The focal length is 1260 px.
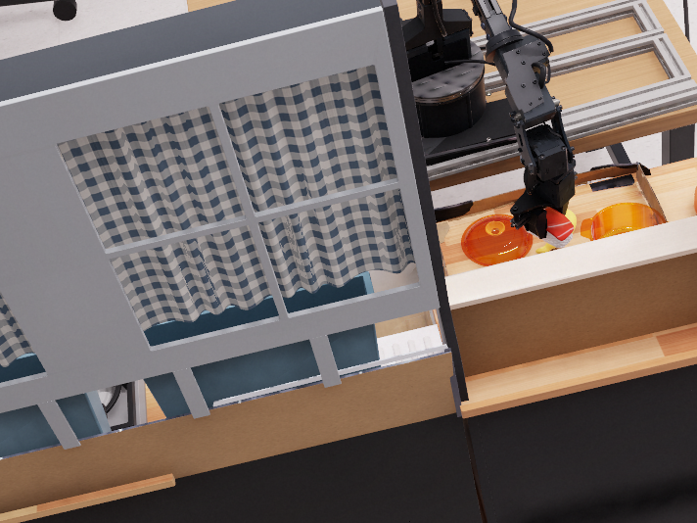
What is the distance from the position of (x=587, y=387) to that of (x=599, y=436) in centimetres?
11.7

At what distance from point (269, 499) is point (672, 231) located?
1.753 feet

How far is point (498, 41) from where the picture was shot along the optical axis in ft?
4.264

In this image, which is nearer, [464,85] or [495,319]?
[495,319]

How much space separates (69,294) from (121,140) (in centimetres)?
17.5

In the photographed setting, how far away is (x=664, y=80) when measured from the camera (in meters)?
1.641

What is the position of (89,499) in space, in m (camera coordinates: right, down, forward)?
(-0.282, 0.260, 1.368)

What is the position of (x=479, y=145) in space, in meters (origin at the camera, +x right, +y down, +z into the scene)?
(0.165, -0.147, 1.602)

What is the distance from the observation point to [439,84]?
158.1 centimetres

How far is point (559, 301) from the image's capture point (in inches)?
52.14

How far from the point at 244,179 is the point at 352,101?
0.123 metres

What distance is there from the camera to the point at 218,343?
123.1cm

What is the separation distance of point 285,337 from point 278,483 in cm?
25.0

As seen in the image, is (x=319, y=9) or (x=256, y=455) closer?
(x=319, y=9)

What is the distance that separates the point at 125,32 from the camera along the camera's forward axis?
3.389 ft

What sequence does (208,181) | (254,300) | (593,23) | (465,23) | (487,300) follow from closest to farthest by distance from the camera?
(208,181)
(254,300)
(487,300)
(465,23)
(593,23)

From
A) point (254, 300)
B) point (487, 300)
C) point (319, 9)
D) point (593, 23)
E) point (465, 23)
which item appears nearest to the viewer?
point (319, 9)

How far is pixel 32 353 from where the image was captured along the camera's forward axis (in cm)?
123.0

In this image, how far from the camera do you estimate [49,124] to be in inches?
39.88

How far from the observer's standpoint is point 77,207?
1079 millimetres

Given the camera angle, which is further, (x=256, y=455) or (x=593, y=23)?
(x=593, y=23)

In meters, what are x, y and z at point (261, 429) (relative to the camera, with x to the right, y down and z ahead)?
(-0.092, 0.179, 1.342)

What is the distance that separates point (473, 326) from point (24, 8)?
205.8 centimetres
